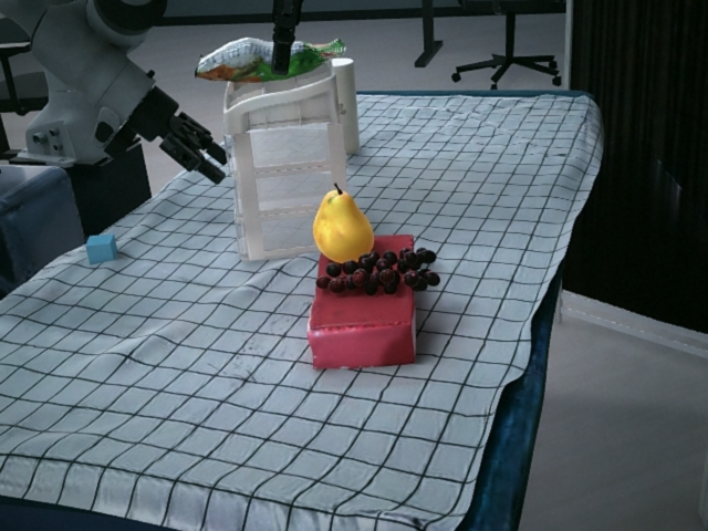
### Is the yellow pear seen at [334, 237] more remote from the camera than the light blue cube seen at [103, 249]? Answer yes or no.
No.

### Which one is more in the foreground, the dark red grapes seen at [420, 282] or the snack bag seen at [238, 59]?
dark red grapes

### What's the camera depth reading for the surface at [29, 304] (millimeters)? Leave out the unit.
1084

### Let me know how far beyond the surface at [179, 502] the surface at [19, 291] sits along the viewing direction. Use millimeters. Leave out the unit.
404

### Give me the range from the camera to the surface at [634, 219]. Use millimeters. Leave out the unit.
2035

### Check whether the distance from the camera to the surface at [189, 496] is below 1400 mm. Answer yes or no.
Yes.

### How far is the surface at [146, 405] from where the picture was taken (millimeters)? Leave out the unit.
861

